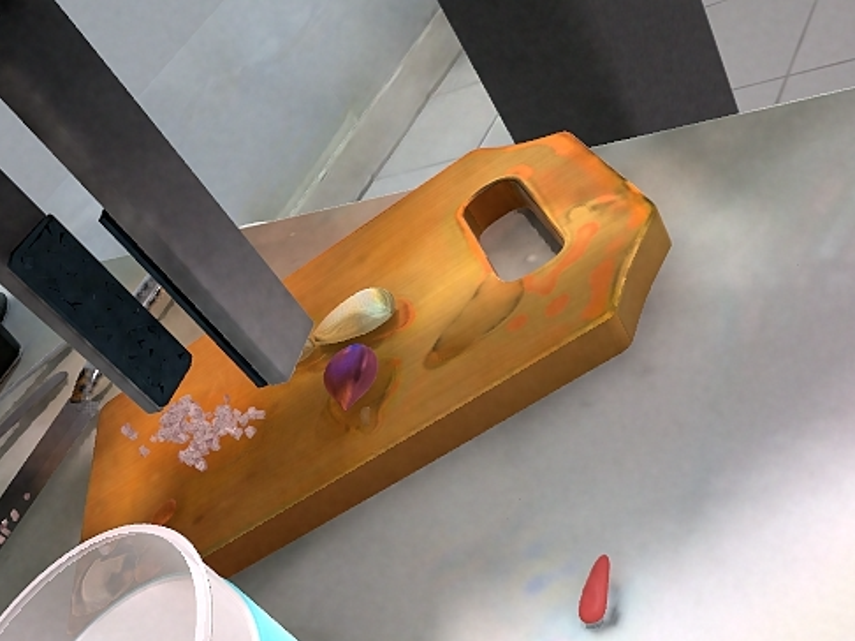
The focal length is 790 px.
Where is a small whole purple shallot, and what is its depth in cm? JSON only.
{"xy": [350, 377], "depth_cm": 24.7}
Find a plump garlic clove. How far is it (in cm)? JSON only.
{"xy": [361, 319], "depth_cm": 27.0}
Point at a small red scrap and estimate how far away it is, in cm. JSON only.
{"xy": [597, 573], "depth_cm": 17.9}
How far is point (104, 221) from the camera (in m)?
0.16
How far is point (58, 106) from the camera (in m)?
0.14
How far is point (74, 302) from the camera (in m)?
0.19
